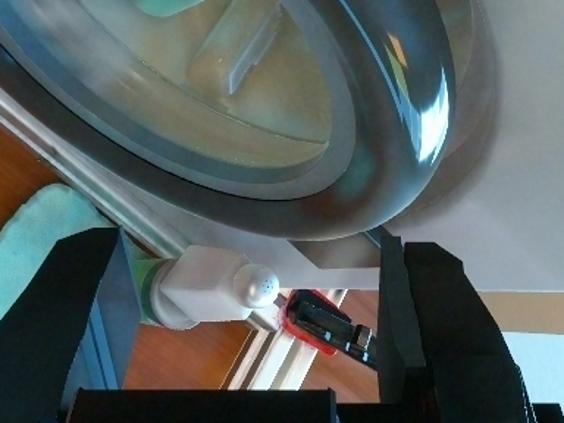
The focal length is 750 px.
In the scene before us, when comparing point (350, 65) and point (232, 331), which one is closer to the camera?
point (350, 65)

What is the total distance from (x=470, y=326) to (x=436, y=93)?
13.0cm

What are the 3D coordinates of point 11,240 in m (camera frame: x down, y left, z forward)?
(0.018, 0.167, 0.466)

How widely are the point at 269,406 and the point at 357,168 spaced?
0.698ft

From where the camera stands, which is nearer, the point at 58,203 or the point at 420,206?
the point at 420,206

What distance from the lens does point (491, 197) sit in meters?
0.294

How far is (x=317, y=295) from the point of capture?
55.9 cm

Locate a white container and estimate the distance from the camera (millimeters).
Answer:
(204, 288), 426 millimeters

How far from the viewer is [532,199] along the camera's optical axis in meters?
0.282

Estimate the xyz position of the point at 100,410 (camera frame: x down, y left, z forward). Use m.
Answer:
(0.020, 0.018, 0.076)

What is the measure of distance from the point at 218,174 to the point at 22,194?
0.182 m

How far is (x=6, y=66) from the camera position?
36.0cm

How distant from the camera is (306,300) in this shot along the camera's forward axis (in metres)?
0.552

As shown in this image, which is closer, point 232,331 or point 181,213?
point 181,213

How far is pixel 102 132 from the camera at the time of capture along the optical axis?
14.97 inches

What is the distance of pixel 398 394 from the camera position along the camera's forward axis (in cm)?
12.2

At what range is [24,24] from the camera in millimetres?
348
